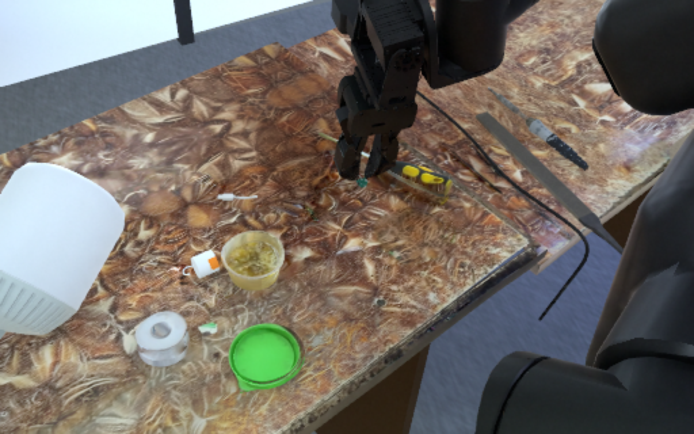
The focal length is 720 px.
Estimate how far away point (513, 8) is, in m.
0.726
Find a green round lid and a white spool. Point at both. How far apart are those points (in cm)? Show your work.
Green round lid: pixel (266, 343), depth ≈ 77.8 cm
White spool: pixel (172, 339), depth ≈ 74.5 cm
Difference in the image plane ≈ 9.4 cm
Depth difference = 77.8 - 74.5 = 3.3 cm
Total distance = √(difference in the image plane² + depth difference²) = √(9.4² + 3.3²) = 10.0 cm
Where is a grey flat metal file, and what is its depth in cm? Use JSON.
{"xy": [541, 174], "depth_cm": 102.2}
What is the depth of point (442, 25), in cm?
74.0
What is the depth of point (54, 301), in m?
0.714
